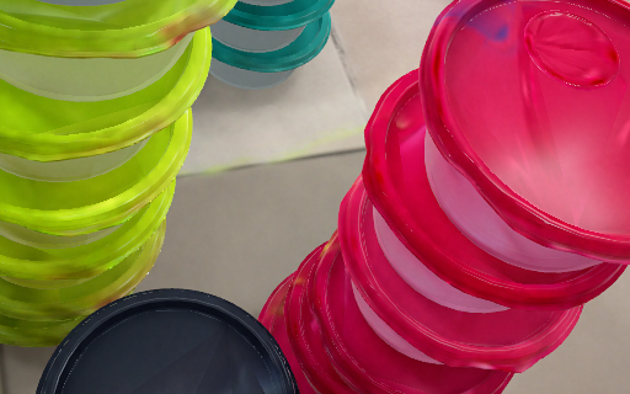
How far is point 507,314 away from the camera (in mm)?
398

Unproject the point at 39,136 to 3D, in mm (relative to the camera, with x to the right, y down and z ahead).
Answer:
(-116, -26, 320)

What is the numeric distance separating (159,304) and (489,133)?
0.209 m

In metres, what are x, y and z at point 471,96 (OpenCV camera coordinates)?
(0.065, -0.042, 0.314)

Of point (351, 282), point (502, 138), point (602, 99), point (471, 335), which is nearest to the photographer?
point (502, 138)

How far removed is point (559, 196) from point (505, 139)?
31 millimetres

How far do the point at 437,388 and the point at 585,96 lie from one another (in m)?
0.191

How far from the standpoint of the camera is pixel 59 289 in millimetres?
476

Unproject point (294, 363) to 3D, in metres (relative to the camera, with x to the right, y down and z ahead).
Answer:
(-0.014, 0.119, 0.541)

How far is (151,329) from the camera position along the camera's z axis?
0.412 meters

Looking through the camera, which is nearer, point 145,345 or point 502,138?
point 502,138

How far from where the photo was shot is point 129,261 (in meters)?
0.497

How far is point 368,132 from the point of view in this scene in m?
0.364

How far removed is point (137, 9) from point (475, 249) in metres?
0.179

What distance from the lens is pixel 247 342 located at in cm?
42.0

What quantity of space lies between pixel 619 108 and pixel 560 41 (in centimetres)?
4.1

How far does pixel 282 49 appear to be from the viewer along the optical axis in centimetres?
69.2

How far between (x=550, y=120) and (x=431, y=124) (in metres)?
0.055

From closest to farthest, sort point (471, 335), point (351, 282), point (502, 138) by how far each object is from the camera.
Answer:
point (502, 138), point (471, 335), point (351, 282)

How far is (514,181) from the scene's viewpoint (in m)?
0.297

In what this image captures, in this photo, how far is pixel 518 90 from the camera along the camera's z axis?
1.054 ft

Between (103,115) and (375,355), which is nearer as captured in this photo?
(103,115)
